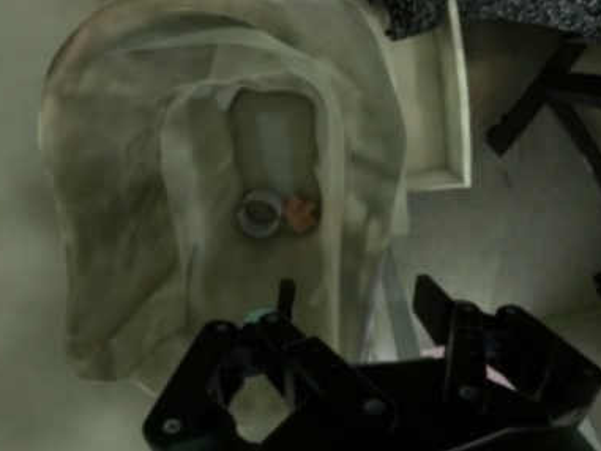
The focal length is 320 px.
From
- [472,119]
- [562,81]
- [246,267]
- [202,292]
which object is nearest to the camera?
[202,292]

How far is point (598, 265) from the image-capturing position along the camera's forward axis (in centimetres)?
113.2

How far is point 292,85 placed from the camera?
13.16 inches

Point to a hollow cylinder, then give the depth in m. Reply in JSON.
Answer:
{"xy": [253, 227], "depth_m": 0.436}

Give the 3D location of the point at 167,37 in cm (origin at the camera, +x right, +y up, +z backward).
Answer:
(-5.6, 8.0, -11.3)

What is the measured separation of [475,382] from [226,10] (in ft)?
0.438

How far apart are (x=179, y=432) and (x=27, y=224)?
0.217 metres

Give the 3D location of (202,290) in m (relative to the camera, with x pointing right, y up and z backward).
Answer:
(-0.096, -0.064, -0.303)

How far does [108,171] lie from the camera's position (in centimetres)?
17.6

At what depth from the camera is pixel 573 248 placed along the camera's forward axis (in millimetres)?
1115

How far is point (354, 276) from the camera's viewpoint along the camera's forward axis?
0.482 feet

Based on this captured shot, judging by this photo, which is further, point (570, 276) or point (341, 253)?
point (570, 276)

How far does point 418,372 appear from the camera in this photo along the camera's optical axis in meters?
0.086

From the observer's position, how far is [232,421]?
0.224 ft

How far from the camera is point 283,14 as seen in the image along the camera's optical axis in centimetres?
8.7

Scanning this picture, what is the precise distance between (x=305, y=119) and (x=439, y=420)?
1.201 feet

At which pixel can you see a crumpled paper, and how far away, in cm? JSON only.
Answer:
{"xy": [302, 213], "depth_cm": 39.5}

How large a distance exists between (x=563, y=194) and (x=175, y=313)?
1437 millimetres

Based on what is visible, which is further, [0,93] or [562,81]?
[562,81]
